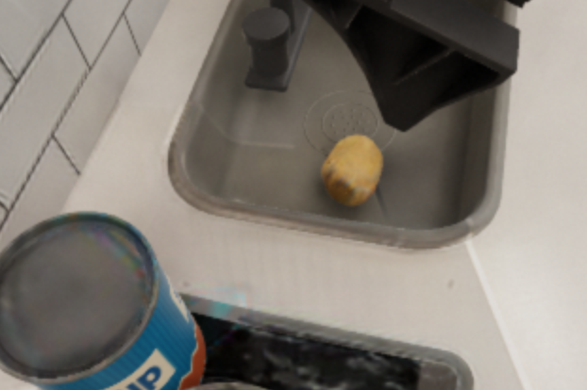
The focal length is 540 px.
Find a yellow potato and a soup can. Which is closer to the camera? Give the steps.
Yellow potato: at (359, 181), depth ~ 33.5 cm
Soup can: at (61, 334), depth ~ 18.1 cm
Depths: 18.1 < 33.5
Answer: soup can
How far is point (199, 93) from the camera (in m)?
0.336
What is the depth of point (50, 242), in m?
0.199
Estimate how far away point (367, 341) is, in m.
0.253
